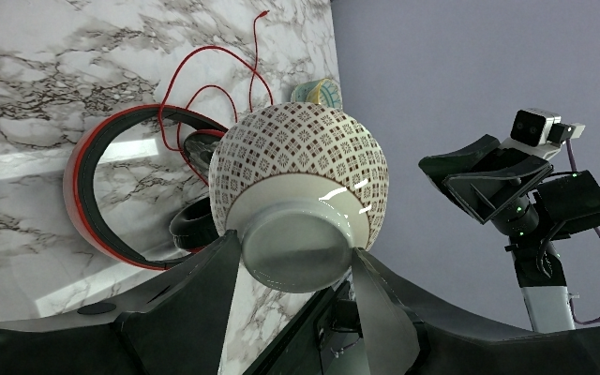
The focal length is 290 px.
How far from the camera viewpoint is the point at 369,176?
151 mm

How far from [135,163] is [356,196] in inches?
10.66

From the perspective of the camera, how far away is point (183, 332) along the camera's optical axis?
8.2 cm

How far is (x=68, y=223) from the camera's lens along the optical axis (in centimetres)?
26.3

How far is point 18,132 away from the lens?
0.24 metres

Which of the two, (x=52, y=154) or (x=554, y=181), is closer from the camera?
(x=52, y=154)

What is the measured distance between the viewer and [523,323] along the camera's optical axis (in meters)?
0.80

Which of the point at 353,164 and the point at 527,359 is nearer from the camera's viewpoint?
the point at 527,359

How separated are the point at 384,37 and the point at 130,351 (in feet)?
3.02

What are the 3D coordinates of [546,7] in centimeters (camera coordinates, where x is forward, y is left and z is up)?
(64.5, -53.9, 39.3)

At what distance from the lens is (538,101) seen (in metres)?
0.69

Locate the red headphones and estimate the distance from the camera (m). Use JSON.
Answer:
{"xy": [201, 229], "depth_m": 0.302}

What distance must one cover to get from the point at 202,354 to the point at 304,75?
2.099 feet

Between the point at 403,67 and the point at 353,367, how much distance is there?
0.84 metres

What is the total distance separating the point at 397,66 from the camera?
2.679 feet

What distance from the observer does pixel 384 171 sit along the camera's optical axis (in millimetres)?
174

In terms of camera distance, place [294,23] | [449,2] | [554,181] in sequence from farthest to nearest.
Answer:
[449,2] → [294,23] → [554,181]

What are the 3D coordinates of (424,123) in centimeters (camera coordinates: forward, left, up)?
(81.3, -34.3, 17.7)
